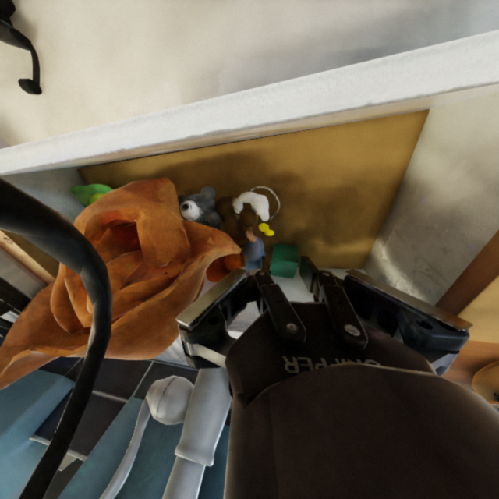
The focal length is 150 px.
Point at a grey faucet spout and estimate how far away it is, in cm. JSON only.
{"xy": [183, 484], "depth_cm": 10.4}
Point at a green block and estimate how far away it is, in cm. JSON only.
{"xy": [287, 256], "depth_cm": 17.8}
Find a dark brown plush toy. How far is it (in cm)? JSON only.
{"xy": [231, 221], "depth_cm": 14.5}
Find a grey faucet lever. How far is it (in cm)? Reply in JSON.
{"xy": [167, 409], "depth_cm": 13.3}
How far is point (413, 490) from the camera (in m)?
0.021
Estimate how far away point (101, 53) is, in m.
0.482
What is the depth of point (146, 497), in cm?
12.3
